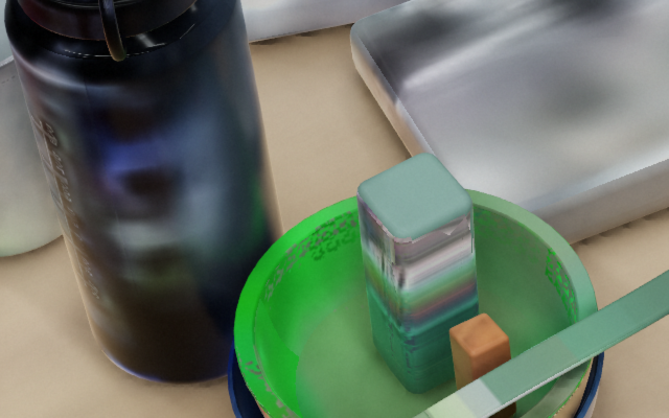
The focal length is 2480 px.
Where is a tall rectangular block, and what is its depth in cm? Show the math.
Pixel: (420, 200)
Endpoints: (364, 278), (476, 268)
Apparent size = √((476 − 364)² + (278 − 268)²) = 112 px
True size ≈ 4.6 cm
Distance from the camera = focal length × true size ÷ apparent size = 2480 × 4.6 ÷ 112 = 101.9 cm
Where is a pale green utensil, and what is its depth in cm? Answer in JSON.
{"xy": [505, 389], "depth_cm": 93.5}
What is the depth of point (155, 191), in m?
0.950
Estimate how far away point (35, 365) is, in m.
1.060
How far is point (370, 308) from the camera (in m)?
1.003
